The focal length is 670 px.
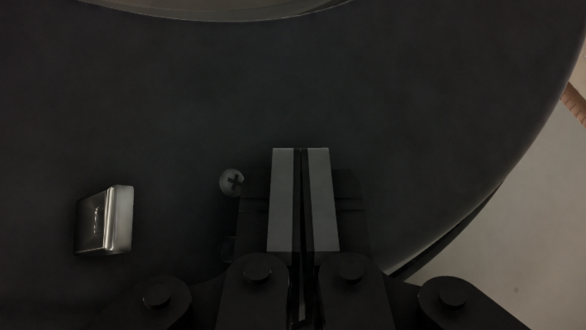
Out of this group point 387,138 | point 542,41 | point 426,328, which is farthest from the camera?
point 542,41

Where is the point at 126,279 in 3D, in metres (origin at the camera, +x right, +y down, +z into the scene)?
(-0.038, 0.026, 0.153)

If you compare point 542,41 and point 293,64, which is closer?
point 293,64

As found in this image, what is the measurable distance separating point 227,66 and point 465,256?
0.553 m

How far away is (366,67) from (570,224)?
0.448 meters

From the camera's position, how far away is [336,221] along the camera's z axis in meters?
0.146

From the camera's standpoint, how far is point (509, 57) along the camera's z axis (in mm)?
240

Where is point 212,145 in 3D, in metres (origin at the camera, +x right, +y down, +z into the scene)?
(-0.021, -0.005, 0.170)

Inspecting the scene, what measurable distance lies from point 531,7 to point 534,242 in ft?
1.333

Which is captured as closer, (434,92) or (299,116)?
(299,116)

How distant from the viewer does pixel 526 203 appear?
625mm

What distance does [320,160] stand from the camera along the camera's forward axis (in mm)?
156

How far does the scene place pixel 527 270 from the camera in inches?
24.31

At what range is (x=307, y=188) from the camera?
148 millimetres

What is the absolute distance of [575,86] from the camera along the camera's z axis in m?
0.427

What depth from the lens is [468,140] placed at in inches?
8.74

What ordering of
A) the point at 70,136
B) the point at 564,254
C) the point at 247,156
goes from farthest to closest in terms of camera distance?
the point at 564,254 > the point at 247,156 > the point at 70,136

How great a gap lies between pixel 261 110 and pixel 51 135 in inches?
2.18

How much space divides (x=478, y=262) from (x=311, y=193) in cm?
55.7

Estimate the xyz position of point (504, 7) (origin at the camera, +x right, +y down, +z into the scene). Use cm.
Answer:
(7.7, -5.7, 24.4)

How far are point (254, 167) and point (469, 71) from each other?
0.305 feet

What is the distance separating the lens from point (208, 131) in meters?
0.170
